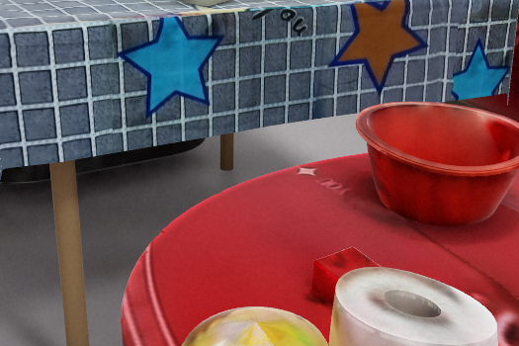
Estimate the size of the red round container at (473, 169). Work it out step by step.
Real span: about 14.2 cm
Edges: (368, 158), (517, 171)
Span in the image = sqrt((517 - 368)^2 + (171 - 158)^2) = 150 px
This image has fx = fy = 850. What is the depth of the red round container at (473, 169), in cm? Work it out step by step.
Depth = focal length * real span / span in the image = 850 * 14.2 / 150 = 80.5 cm
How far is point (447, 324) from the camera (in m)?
0.486
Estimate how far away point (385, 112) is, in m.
0.889
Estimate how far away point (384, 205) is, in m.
0.850
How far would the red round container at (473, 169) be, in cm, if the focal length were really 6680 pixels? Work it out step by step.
Depth = focal length * real span / span in the image = 6680 * 14.2 / 150 = 632.4 cm
